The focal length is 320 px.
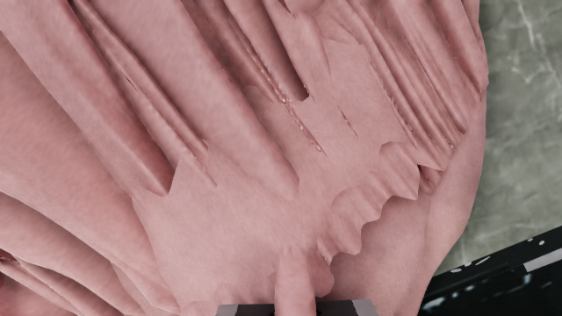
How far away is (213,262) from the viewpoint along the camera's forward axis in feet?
0.326

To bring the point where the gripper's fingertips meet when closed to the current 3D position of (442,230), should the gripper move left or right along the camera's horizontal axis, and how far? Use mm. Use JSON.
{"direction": "right", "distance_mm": 52}

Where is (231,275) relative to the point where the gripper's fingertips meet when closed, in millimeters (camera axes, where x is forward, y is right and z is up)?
(12, -19, 9)

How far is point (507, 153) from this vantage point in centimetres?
12.9

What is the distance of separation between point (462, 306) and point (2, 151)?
185mm

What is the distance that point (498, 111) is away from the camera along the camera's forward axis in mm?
127

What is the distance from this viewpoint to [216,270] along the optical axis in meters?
0.100

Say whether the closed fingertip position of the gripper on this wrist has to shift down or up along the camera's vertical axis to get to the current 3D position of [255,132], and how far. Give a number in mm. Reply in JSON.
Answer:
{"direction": "up", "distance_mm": 52}

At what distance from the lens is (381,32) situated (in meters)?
0.096

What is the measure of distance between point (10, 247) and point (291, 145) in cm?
9.7

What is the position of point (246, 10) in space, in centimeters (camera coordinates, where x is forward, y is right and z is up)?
(9.8, -1.1, 4.5)

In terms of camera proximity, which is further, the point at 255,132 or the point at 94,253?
the point at 94,253

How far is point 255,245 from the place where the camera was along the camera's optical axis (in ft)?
0.291

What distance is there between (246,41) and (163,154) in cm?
4.8

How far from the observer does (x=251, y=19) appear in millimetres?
98

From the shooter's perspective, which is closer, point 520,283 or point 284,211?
point 284,211

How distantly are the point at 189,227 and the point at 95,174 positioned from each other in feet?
0.127

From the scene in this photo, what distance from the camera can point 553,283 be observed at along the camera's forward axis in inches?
5.57

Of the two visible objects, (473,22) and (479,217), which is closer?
(473,22)

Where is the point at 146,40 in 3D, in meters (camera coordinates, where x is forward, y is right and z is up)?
(0.094, -0.040, 0.035)

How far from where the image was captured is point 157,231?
0.350 feet

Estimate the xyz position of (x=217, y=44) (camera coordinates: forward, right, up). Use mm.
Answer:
(102, -20, 36)

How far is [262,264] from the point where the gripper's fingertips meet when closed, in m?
0.018

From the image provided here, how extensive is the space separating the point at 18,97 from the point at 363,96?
0.112 meters

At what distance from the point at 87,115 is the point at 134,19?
0.032m

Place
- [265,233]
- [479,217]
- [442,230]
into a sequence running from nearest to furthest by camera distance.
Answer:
[265,233] < [442,230] < [479,217]

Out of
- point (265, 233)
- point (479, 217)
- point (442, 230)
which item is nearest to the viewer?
point (265, 233)
